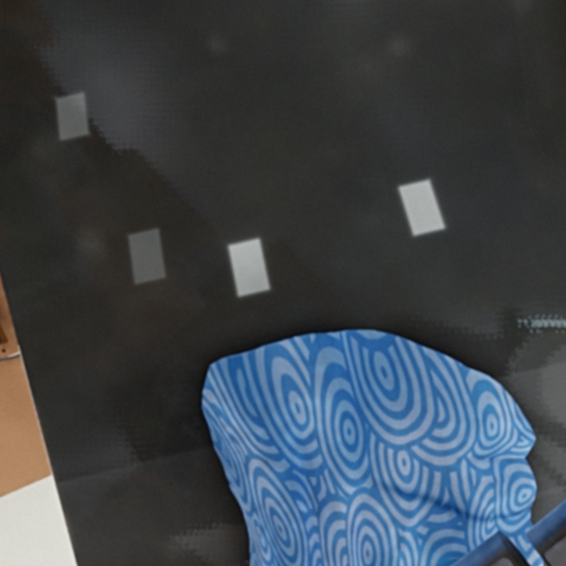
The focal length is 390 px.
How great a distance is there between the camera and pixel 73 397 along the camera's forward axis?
16.2 cm

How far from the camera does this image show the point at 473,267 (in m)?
0.151

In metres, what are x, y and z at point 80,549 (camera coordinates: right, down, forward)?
(-0.082, 0.109, 0.160)

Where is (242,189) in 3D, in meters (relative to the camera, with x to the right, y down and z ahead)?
(-0.015, -0.037, 0.159)

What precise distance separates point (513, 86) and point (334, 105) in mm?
72

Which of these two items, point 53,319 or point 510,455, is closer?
point 510,455

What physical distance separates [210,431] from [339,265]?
0.085 meters

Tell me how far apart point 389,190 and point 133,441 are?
0.474 ft

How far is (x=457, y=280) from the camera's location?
15.2 centimetres

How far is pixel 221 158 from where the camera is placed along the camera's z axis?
160 mm

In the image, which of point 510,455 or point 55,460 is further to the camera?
point 55,460

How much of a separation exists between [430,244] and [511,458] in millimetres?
91

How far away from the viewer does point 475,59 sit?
0.154m

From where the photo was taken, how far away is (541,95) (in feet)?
0.496

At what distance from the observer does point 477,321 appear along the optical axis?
0.151 metres

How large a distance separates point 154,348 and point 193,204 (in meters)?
0.059

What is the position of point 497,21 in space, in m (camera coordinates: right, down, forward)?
(0.086, -0.104, 0.153)

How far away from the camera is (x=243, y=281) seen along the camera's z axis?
158 mm

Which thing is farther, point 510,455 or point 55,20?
point 55,20

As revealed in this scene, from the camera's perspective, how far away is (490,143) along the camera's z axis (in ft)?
0.500

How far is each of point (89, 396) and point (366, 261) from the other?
0.407 feet
